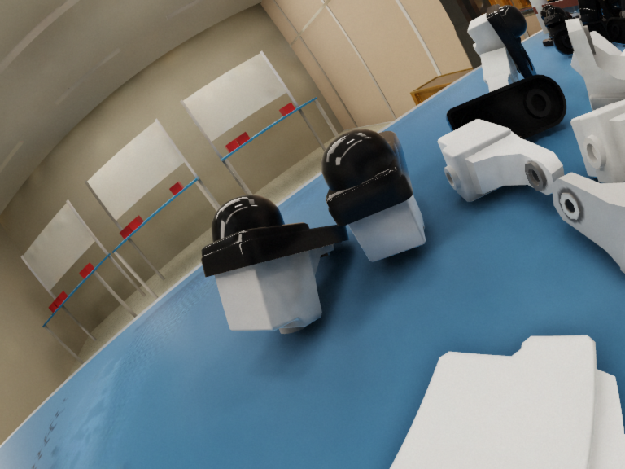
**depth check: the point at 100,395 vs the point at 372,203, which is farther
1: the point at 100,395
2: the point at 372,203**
1: the point at 100,395

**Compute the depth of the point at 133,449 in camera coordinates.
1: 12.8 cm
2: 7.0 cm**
2: 7.0 cm

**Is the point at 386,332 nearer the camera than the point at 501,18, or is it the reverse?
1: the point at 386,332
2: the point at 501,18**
1: the point at 386,332

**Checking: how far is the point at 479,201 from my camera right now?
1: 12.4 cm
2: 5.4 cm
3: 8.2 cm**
3: 8.2 cm

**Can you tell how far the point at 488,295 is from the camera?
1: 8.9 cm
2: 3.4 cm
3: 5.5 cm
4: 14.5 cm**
3: 5.5 cm

